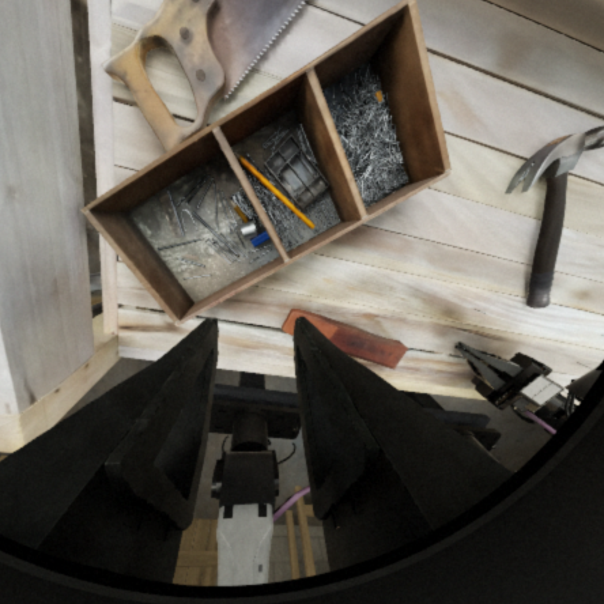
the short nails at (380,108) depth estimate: 10 inches
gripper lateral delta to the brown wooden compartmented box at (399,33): right 6 inches
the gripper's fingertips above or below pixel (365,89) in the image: below
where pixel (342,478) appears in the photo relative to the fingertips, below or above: below
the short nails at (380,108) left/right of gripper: right
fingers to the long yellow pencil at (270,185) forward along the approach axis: 9 inches
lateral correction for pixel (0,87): left 7 inches
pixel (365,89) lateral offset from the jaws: right 5 inches
